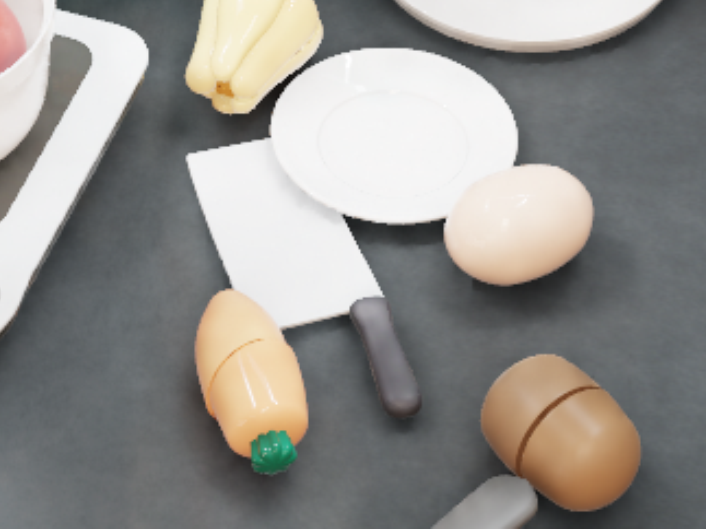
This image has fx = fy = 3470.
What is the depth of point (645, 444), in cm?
129.1
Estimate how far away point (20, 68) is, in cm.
131.7
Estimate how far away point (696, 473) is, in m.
1.281
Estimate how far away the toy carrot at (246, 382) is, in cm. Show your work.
Actual span ≈ 3.6 cm
Opposite edges: (203, 393), (299, 369)
Span in the image = √((299 − 203)² + (393 − 369)²) = 99 px
Depth = focal length × actual span ÷ span in the image = 3470 × 3.6 ÷ 99 = 126.2 cm
